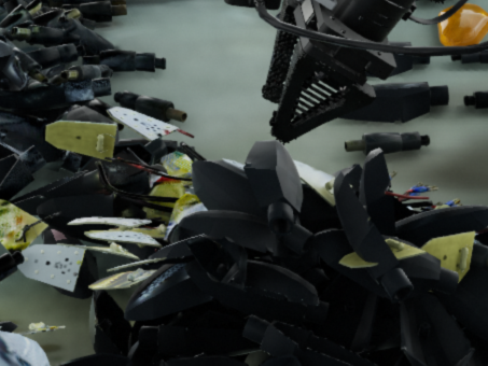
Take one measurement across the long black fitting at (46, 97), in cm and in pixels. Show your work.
Physical size ≈ 8.9 cm
Edge pixels: (1, 106), (110, 86)
Size in pixels = sqrt((110 - 1)^2 + (106 - 86)^2) = 111 px
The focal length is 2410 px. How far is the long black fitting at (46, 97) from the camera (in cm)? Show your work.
Depth = focal length * physical size / size in pixels = 2410 * 8.9 / 111 = 193.2 cm
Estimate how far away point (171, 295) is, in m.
1.593
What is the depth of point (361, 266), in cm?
147.1
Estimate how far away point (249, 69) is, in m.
2.058
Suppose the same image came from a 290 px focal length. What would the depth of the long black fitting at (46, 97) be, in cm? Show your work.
Depth = focal length * physical size / size in pixels = 290 * 8.9 / 111 = 23.3 cm
